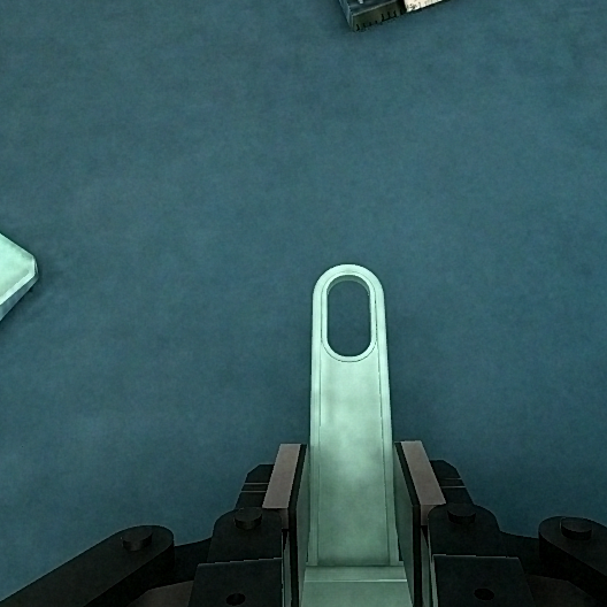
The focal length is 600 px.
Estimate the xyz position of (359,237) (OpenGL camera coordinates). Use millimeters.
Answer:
(24, 28, -252)

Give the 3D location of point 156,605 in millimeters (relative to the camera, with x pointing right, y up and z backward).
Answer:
(-24, -49, -103)

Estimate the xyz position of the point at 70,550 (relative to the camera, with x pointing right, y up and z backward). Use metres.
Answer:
(-0.083, -0.087, -0.227)

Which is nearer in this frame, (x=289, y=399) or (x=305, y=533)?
(x=305, y=533)

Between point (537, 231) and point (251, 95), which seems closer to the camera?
point (537, 231)

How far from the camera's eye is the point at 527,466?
0.226m

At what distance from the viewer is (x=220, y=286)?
0.817ft

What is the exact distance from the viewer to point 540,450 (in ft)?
0.746

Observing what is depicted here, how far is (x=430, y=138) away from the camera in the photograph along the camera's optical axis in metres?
0.262

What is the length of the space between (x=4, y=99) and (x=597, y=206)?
269 millimetres

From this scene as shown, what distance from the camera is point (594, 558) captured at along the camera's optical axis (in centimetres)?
9.5

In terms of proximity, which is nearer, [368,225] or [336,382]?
[336,382]

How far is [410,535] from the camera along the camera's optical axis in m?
0.122

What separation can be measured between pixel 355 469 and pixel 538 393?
0.106 meters

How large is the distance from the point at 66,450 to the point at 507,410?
0.549ft

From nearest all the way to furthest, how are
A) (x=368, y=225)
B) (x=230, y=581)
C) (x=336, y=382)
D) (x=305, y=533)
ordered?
(x=230, y=581)
(x=305, y=533)
(x=336, y=382)
(x=368, y=225)

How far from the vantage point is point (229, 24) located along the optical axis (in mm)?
282

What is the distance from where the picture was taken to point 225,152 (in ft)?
0.868

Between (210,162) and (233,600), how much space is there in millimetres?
209

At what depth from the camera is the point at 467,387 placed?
234 mm

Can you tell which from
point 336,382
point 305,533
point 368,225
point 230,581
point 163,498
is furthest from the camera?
point 368,225

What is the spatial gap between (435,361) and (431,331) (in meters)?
0.012
